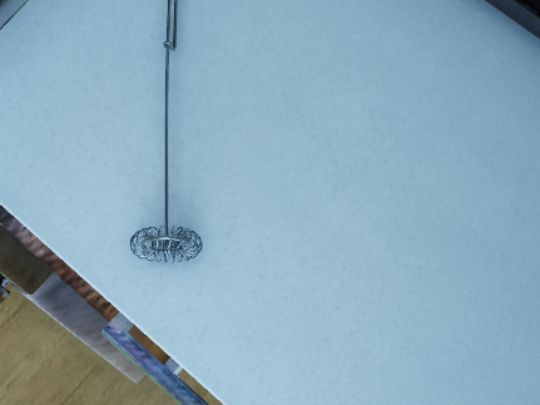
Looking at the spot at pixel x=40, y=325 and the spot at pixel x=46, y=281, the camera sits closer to the spot at pixel x=46, y=281.
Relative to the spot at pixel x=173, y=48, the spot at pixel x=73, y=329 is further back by 54 cm.
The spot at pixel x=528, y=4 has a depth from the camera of 85 cm.
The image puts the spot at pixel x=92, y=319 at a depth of 145 cm.
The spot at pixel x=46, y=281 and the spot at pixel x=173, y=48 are 47 cm apart.
